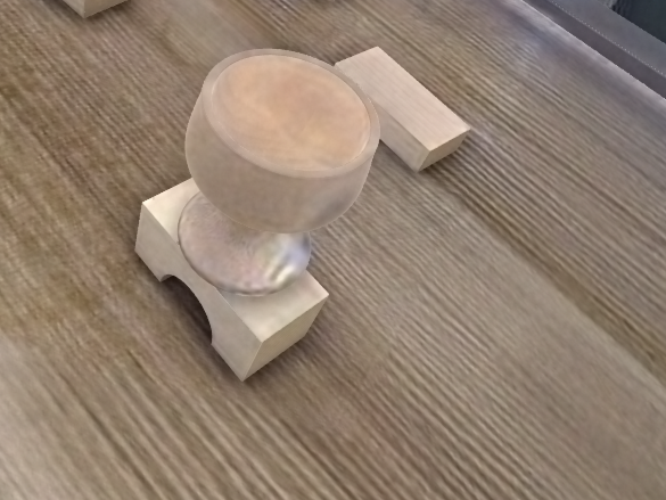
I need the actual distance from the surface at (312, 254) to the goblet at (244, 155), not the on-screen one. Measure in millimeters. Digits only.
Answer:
108
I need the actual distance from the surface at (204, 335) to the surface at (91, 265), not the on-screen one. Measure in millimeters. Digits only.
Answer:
47
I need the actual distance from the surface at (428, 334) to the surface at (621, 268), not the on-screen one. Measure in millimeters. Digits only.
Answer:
102
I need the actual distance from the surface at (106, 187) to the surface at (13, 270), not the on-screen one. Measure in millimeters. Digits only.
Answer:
49
